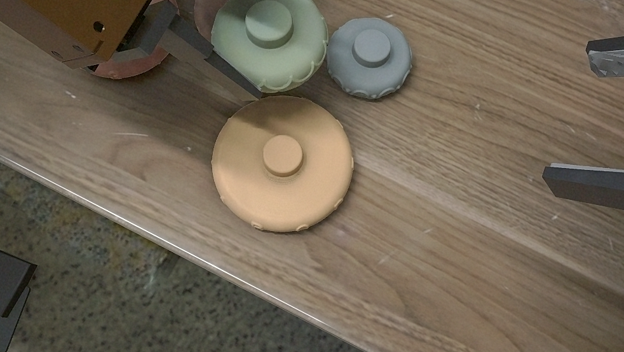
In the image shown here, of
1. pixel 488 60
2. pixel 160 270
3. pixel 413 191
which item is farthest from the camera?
pixel 160 270

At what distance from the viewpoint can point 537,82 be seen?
0.39 metres

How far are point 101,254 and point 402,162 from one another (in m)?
1.00

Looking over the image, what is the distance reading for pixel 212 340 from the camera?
3.785 feet

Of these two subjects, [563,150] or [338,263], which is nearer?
[338,263]

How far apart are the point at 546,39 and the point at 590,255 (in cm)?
16.3

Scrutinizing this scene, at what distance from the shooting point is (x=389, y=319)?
1.108ft

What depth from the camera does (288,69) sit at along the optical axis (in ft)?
0.96

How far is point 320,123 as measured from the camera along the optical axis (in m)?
0.35

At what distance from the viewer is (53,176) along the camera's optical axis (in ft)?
1.16

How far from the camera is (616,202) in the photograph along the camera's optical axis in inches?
7.21

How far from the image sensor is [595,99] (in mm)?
388

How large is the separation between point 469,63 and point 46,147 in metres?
0.30

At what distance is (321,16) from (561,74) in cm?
20.0

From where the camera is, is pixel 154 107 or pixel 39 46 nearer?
pixel 39 46

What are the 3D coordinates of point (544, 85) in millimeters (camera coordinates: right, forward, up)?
(171, 389, 66)

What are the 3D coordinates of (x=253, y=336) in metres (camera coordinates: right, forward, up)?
(-0.127, 1.160, -0.350)

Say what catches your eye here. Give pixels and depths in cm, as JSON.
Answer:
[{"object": "blue gray ring", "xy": [377, 54], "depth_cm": 36.0}]
